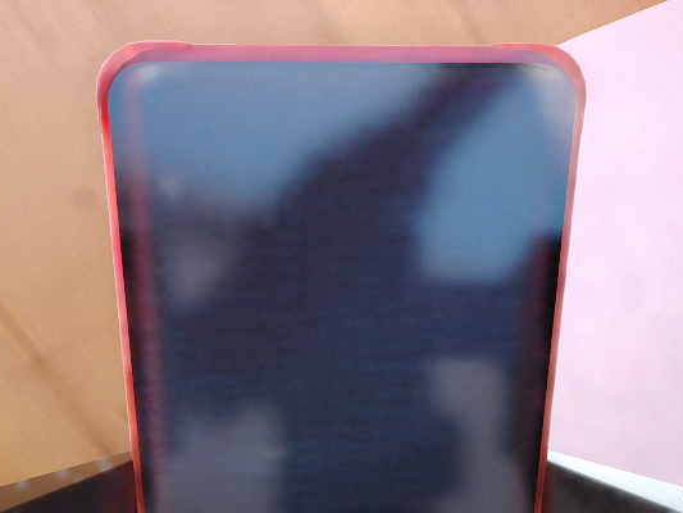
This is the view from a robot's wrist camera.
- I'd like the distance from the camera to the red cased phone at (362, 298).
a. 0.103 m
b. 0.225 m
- a
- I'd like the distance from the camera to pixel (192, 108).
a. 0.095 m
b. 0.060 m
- a
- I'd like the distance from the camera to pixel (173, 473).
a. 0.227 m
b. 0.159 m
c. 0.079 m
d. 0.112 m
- d
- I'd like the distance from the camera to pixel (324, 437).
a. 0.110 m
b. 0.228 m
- a
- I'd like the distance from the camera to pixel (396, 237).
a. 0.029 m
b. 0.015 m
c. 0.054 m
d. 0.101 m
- d
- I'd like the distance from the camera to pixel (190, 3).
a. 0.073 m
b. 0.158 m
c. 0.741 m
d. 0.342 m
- b
